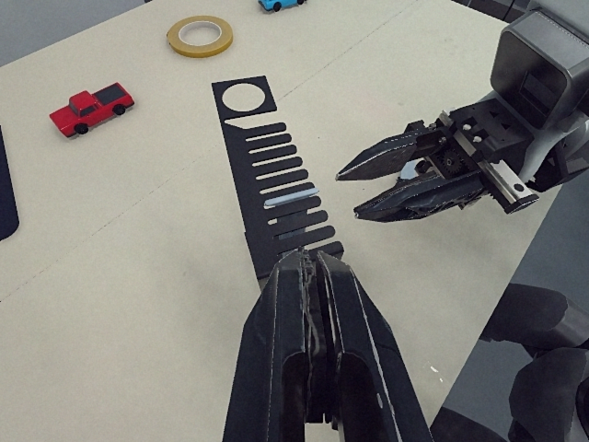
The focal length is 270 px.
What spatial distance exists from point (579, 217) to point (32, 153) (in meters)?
1.884

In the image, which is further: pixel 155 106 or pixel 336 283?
pixel 155 106

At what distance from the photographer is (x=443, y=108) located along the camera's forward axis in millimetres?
441

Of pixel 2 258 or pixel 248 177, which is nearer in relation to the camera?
pixel 248 177

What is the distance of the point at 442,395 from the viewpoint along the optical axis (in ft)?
0.860

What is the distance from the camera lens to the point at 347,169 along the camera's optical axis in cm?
16.9

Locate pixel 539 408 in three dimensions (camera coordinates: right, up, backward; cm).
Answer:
(28.4, -21.7, -31.5)

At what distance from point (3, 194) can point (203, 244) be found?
0.891 ft

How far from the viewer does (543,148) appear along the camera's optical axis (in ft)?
0.502

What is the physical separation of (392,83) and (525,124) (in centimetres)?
36.0

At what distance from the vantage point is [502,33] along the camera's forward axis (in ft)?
0.412

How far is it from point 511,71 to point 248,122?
344mm

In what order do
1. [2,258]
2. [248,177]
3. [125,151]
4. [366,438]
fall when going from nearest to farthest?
1. [366,438]
2. [248,177]
3. [2,258]
4. [125,151]

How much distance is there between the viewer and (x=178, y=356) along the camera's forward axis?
0.272 m

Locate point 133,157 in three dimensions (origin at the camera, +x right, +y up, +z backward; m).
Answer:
(-0.226, 0.090, -0.383)

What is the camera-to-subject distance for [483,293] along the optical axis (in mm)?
308

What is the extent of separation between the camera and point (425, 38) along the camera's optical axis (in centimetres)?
52.8
